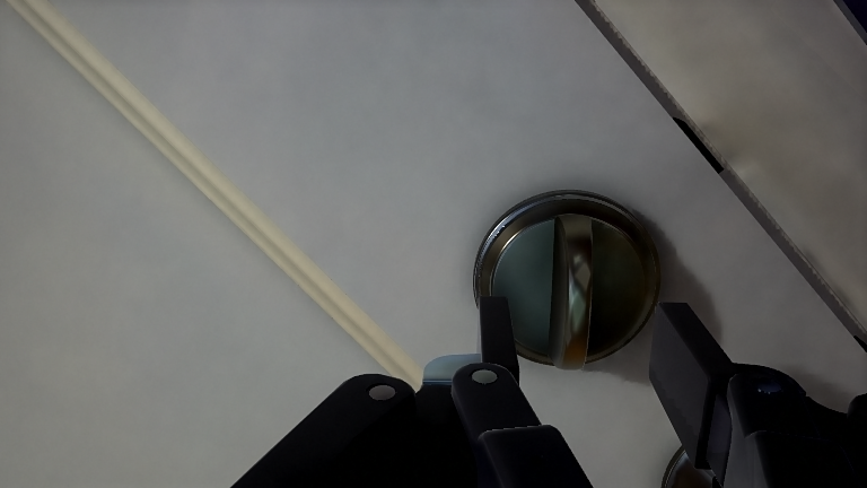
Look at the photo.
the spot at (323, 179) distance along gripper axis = 7 centimeters
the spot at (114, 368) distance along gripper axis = 8 centimeters
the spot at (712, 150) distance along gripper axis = 7 centimeters
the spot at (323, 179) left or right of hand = left
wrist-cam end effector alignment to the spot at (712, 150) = right by 5 centimeters, then up by 3 centimeters
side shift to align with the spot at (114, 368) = left by 17 centimeters
